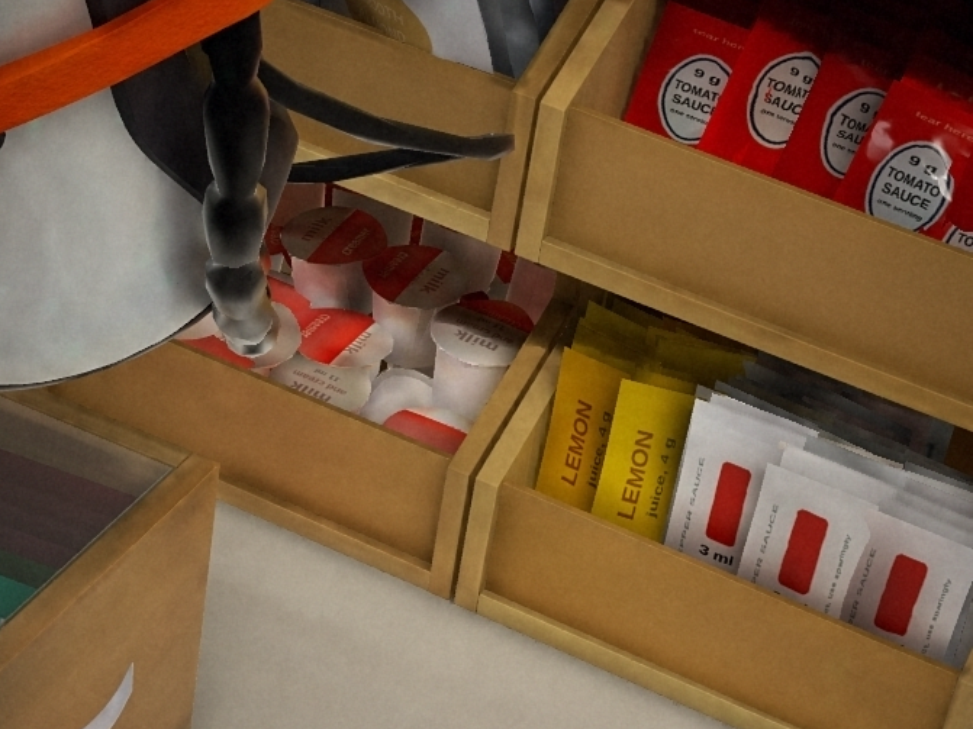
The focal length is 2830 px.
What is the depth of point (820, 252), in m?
0.770
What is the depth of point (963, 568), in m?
0.803
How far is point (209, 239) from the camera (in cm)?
50.0
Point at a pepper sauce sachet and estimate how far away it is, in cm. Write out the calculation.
Location: (801, 544)
Endpoints: (752, 521), (858, 561)
Size in pixels = √((858 − 752)² + (561 − 521)²) = 113 px
Real size ≈ 3.3 cm
Distance = focal length × real size / size in pixels = 2830 × 3.3 / 113 = 82.6 cm
